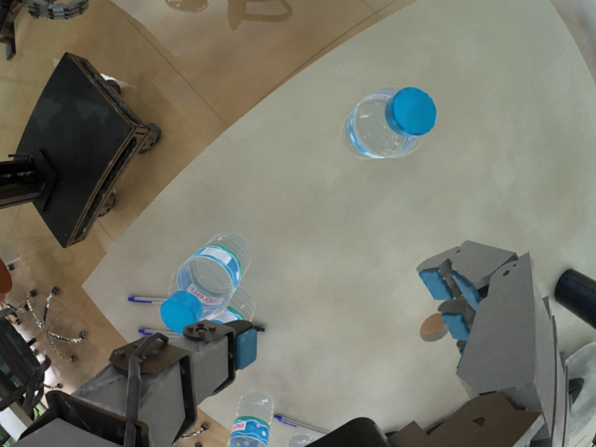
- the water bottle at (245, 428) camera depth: 12 inches
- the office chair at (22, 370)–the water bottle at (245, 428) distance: 62 inches
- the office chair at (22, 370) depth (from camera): 31 inches
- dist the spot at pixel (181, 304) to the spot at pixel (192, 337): 3 inches
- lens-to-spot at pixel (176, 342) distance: 4 inches
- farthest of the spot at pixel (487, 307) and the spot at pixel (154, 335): the spot at pixel (154, 335)
